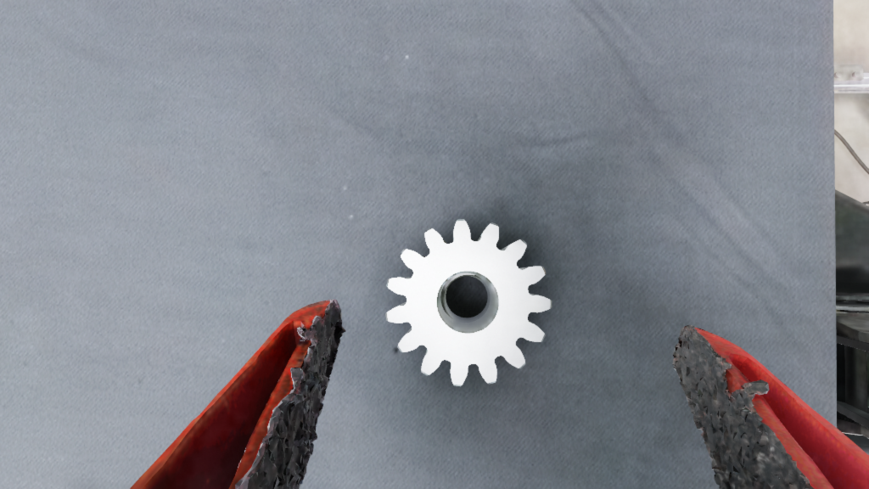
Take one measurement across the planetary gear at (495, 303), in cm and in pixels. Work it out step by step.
Actual size ≈ 3.7 cm
Opposite edges: (406, 301), (551, 305)
Apparent size = sqrt((551 - 406)^2 + (305 - 301)^2) = 145 px
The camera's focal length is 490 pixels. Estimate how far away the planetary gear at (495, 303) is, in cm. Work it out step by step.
Distance from the camera = focal length * actual size / apparent size = 490 * 3.7 / 145 = 12.5 cm
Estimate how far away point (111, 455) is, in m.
0.18
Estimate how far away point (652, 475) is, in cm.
16.8
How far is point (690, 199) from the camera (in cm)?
17.3
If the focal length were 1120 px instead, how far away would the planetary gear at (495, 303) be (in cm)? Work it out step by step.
Distance from the camera = focal length * actual size / apparent size = 1120 * 3.7 / 145 = 28.6 cm
